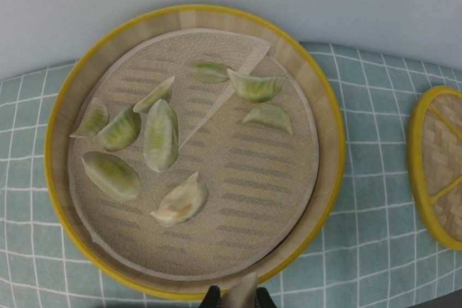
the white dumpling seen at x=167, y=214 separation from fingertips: 9 cm.
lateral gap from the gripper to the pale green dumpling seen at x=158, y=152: Left by 7 cm.
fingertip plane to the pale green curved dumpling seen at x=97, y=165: 7 cm.
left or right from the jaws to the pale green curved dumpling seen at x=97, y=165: Left.
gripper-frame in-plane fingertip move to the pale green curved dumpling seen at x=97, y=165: Left by 12 cm; up by 6 cm.
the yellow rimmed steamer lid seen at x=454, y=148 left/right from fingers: Right by 30 cm.
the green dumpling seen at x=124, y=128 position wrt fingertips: Left by 10 cm; up by 9 cm; forward by 9 cm.
